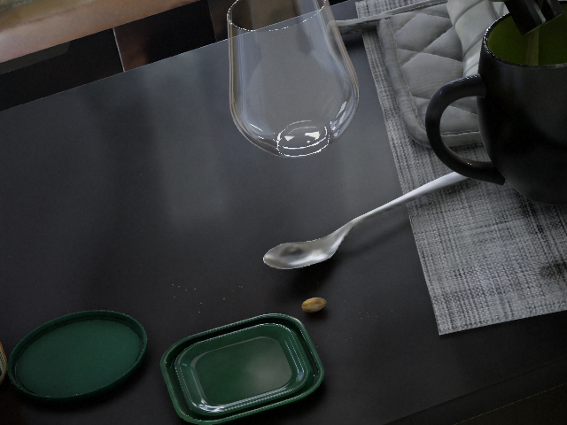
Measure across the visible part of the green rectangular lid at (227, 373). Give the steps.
Real size ≈ 9.0 cm
Endpoints: (168, 391), (314, 347)
Apparent size = √((314 - 168)² + (391 - 347)²) = 152 px
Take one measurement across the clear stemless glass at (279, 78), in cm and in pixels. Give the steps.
Real size ≈ 8.8 cm
Endpoints: (229, 80), (356, 77)
Apparent size = √((356 - 229)² + (80 - 77)²) = 127 px
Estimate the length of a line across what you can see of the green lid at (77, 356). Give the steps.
Real size ≈ 8.8 cm
Endpoints: (9, 379), (146, 334)
Apparent size = √((146 - 9)² + (379 - 334)²) = 144 px
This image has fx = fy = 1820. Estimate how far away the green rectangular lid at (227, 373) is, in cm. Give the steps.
Depth = focal length × real size / apparent size = 1820 × 9.0 / 152 = 107.8 cm
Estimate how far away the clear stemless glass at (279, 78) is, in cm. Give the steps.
Depth = focal length × real size / apparent size = 1820 × 8.8 / 127 = 126.1 cm
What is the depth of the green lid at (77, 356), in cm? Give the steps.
Depth = focal length × real size / apparent size = 1820 × 8.8 / 144 = 111.2 cm
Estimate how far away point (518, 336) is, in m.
1.070
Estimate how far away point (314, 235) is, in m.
1.194
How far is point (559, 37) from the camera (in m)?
1.188
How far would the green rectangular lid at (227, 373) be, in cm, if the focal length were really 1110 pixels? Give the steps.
Depth = focal length × real size / apparent size = 1110 × 9.0 / 152 = 65.7 cm
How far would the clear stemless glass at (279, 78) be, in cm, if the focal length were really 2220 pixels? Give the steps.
Depth = focal length × real size / apparent size = 2220 × 8.8 / 127 = 153.8 cm
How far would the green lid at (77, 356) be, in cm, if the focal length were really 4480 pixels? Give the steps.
Depth = focal length × real size / apparent size = 4480 × 8.8 / 144 = 273.8 cm
